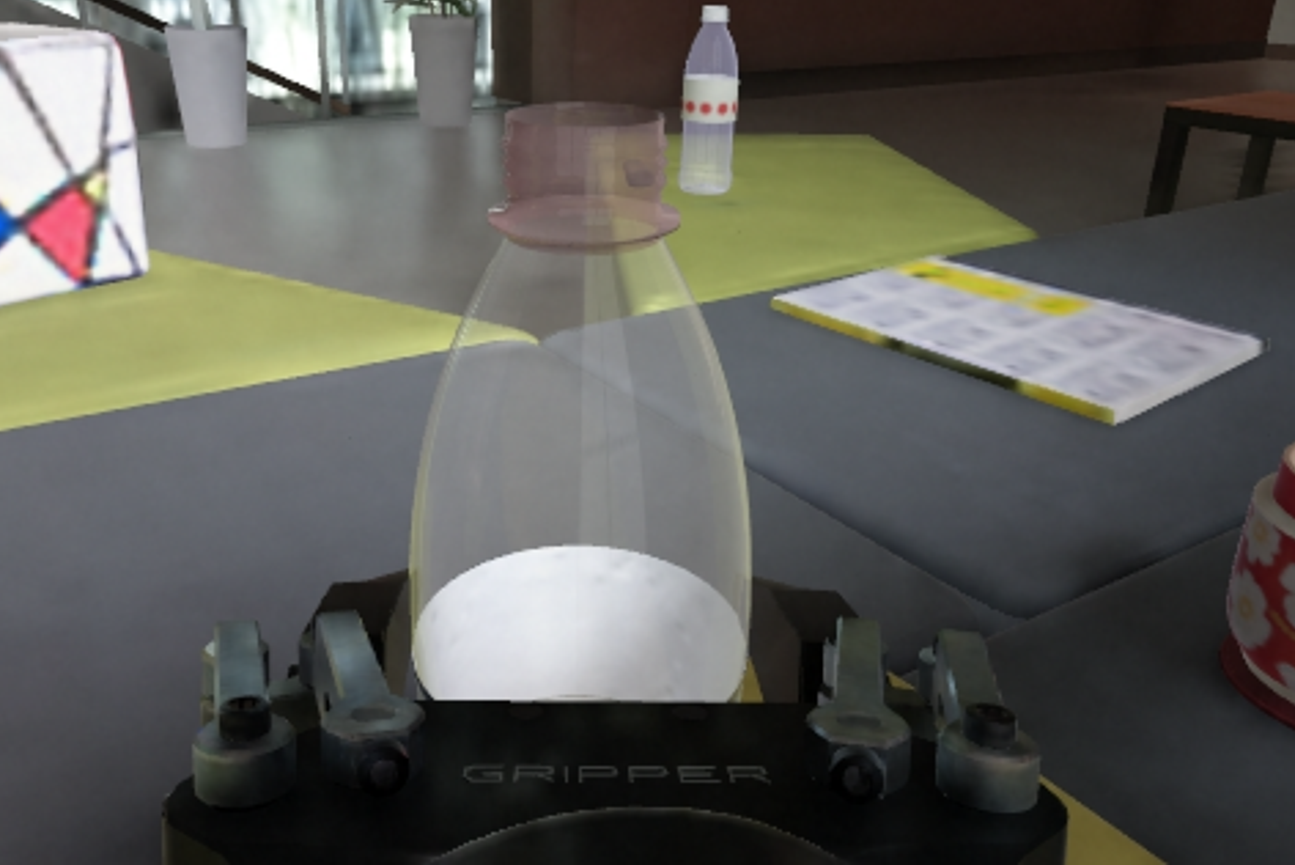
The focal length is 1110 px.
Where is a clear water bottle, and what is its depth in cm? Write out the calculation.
Pixel: (525, 597)
Edges: (433, 400), (731, 403)
Size in the image = √((731 - 433)² + (403 - 400)²) = 298 px
True size ≈ 5.1 cm
Depth = focal length · true size / size in the image = 1110 · 5.1 / 298 = 19.0 cm
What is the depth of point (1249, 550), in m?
0.462
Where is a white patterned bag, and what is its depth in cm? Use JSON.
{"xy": [37, 130], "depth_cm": 88.9}
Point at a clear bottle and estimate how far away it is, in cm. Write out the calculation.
Pixel: (698, 174)
Edges: (703, 194), (715, 22)
Size in the image = √((715 - 703)² + (194 - 22)²) = 172 px
True size ≈ 19.9 cm
Depth = focal length · true size / size in the image = 1110 · 19.9 / 172 = 128.4 cm
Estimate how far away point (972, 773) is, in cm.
11.2
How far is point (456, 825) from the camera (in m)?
0.109
